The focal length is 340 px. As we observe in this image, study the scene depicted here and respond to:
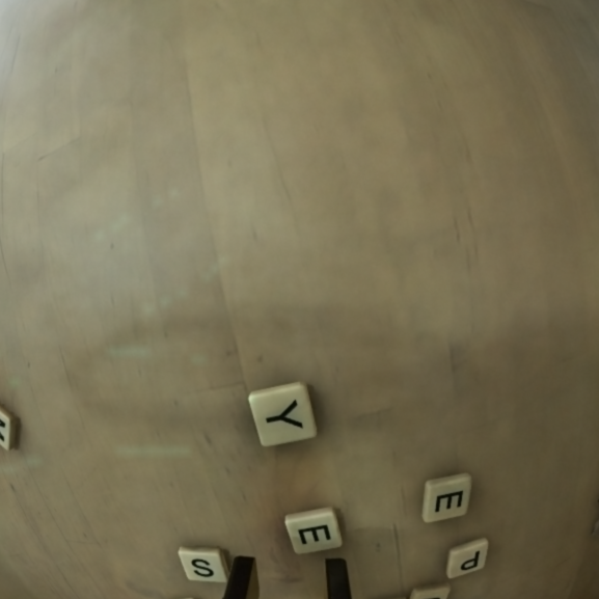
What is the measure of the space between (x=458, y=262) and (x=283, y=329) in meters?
0.06

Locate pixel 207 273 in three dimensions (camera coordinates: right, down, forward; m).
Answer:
(-0.030, -0.009, 0.108)

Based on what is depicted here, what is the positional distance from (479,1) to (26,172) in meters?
0.21

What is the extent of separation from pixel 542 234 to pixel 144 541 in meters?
0.21

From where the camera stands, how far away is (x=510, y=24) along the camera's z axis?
10.4cm

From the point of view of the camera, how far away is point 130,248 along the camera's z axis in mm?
107

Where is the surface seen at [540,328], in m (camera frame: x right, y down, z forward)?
(0.092, 0.009, 0.108)

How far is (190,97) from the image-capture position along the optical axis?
106 millimetres

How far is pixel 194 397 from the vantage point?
109 mm

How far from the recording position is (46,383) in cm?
10.9

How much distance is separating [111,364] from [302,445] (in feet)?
0.24

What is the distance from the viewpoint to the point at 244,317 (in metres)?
0.11

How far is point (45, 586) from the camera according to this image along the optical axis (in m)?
0.11

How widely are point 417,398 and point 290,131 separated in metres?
0.10

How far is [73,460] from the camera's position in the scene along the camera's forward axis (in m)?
0.11

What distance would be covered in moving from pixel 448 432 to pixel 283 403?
62mm

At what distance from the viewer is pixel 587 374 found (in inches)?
4.29

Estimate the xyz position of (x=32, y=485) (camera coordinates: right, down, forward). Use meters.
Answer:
(-0.129, 0.084, 0.111)
